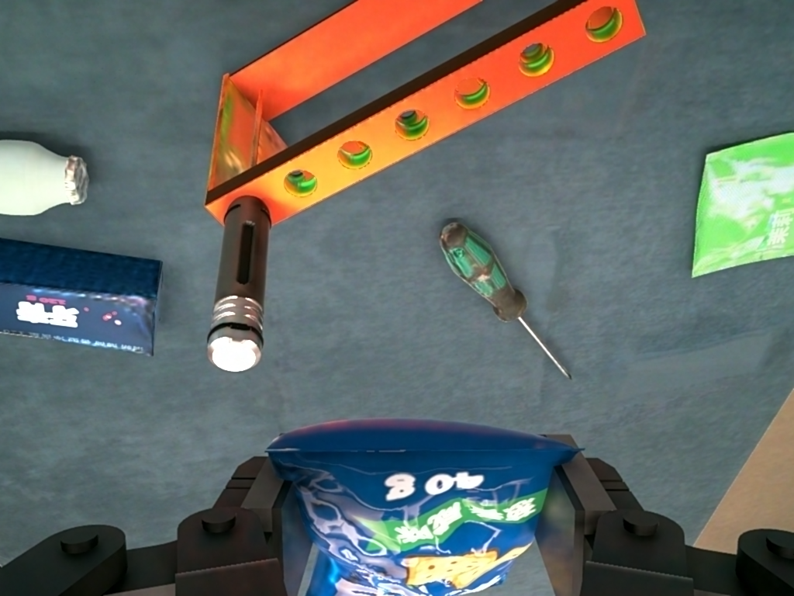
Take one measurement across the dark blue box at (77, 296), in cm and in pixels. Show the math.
True size ≈ 5.6 cm
Edges: (71, 342), (84, 249)
Size in pixels = √((84 − 71)² + (342 − 249)²) = 94 px
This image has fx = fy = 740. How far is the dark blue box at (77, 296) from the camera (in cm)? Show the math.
Distance = focal length × true size ÷ size in pixels = 740 × 5.6 ÷ 94 = 44.1 cm
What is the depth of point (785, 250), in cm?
47.5
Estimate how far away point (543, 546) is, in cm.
14.2
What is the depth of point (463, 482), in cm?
13.0
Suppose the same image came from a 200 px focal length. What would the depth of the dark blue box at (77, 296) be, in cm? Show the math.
Distance = focal length × true size ÷ size in pixels = 200 × 5.6 ÷ 94 = 11.9 cm
